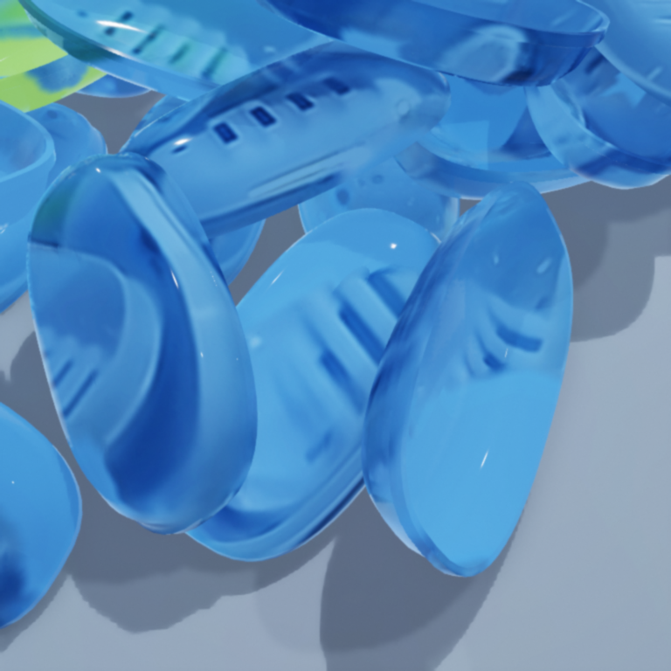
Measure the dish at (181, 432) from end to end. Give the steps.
Actual size ≈ 10.3 cm
Edge pixels: (85, 158), (196, 526)
Size in the image = √((196 - 85)² + (526 - 158)²) = 384 px
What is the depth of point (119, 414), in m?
0.170
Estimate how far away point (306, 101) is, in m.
0.212
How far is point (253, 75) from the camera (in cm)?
23.1
